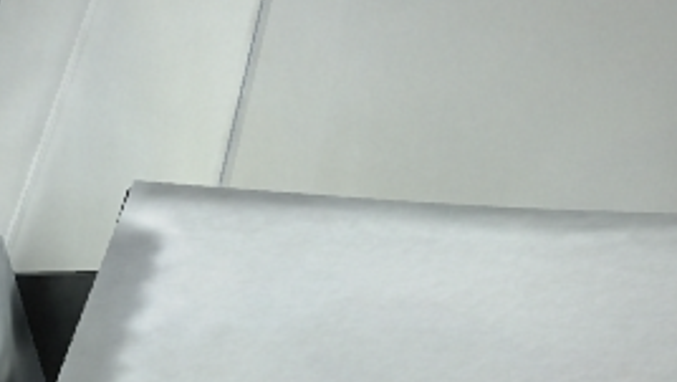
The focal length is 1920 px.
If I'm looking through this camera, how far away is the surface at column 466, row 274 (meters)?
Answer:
0.26 m
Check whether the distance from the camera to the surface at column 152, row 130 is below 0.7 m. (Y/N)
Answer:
Y
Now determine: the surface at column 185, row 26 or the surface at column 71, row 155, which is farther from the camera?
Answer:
The surface at column 185, row 26
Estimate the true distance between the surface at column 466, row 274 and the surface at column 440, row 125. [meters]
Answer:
0.25 m
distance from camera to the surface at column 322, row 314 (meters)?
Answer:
0.26 m
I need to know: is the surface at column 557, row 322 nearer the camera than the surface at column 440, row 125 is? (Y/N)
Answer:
Y
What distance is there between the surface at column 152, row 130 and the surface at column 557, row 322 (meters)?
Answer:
0.19 m
